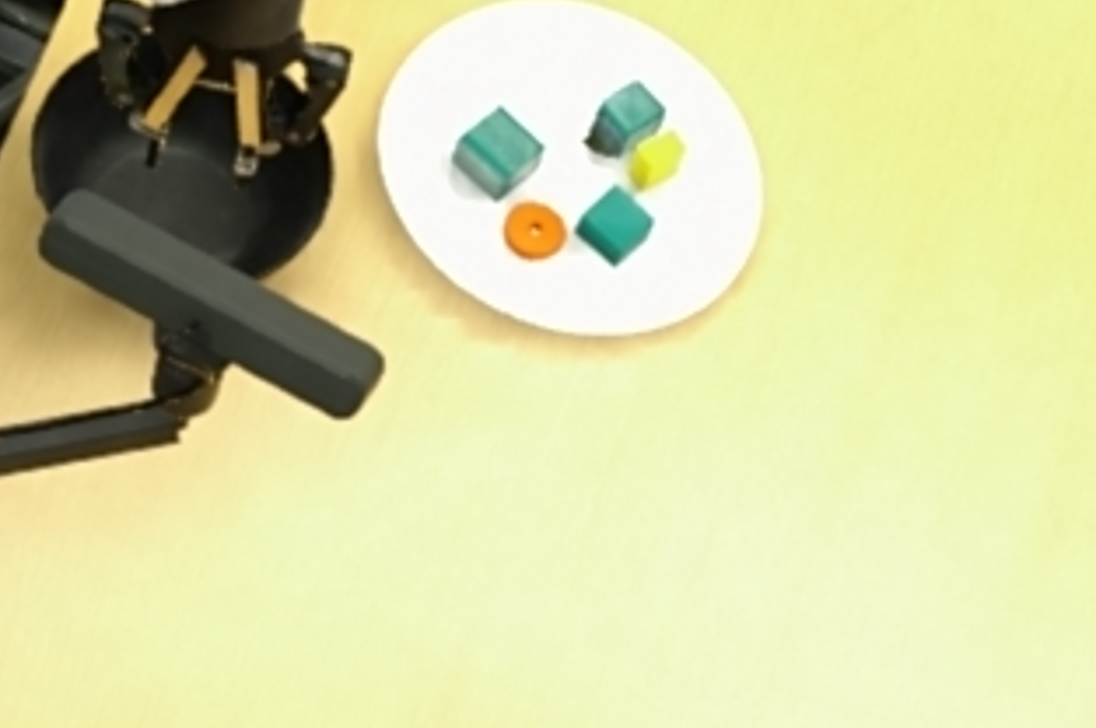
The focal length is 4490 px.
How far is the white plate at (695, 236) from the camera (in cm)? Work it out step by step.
Real size ≈ 22.8 cm
Edges: (437, 35), (707, 304)
Size in pixels = √((707 − 437)² + (304 − 35)²) = 381 px
Distance = focal length × real size ÷ size in pixels = 4490 × 22.8 ÷ 381 = 268.7 cm
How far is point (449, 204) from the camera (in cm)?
260.8
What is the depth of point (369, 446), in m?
2.528
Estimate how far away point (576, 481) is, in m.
2.545
